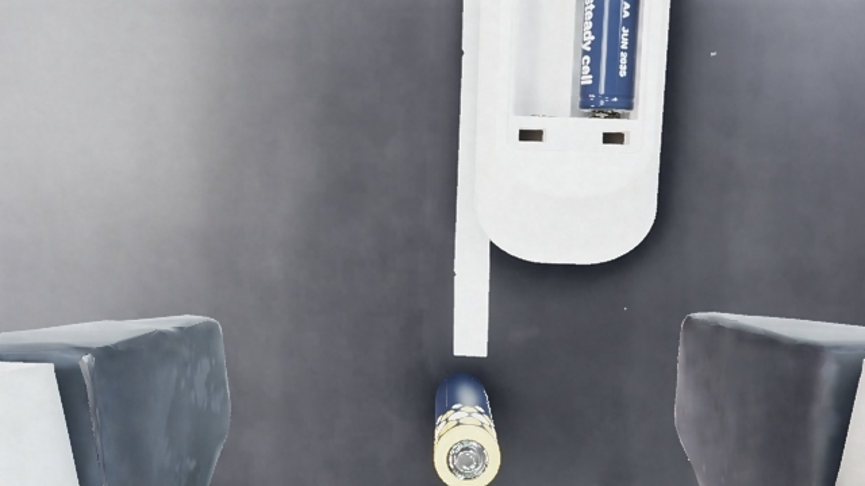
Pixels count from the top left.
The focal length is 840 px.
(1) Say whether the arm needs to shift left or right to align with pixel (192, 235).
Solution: left
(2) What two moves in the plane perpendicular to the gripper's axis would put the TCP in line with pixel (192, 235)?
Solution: 67 millimeters left and 32 millimeters down
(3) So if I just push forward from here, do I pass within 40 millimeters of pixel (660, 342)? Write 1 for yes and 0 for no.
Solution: 0
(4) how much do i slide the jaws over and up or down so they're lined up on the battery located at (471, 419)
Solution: 7 millimeters right and 60 millimeters down
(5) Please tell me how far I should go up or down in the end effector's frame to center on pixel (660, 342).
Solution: 61 millimeters down
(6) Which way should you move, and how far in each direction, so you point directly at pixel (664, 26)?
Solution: 56 millimeters right and 23 millimeters up
